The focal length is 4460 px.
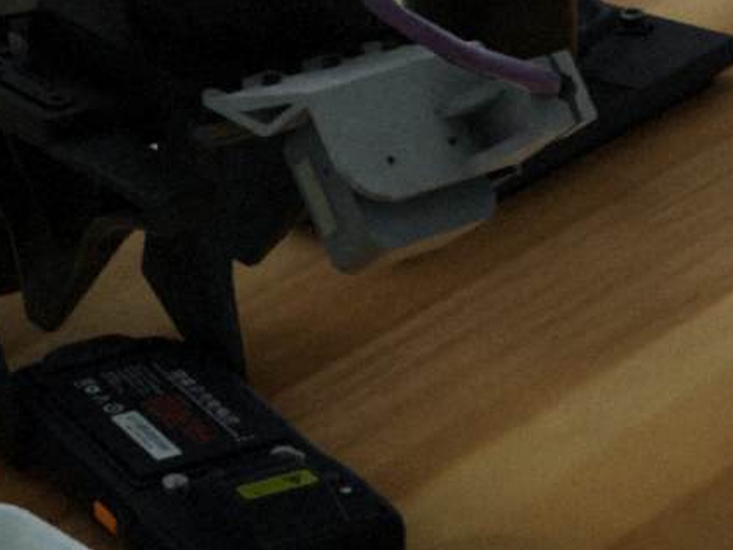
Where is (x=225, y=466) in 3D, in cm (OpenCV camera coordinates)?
(-4.2, 5.7, 133.0)

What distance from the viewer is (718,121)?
161.7 centimetres

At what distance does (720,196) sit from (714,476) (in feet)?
0.71

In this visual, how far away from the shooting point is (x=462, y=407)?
1.41 metres

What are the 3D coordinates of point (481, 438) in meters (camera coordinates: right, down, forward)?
(0.036, 0.051, 1.388)

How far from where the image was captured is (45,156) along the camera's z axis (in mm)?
1237

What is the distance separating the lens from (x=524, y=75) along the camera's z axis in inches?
44.24

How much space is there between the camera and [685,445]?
1.38 meters

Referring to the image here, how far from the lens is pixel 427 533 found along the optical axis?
1331 millimetres

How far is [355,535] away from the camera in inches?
50.95

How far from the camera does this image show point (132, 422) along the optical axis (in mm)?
1351
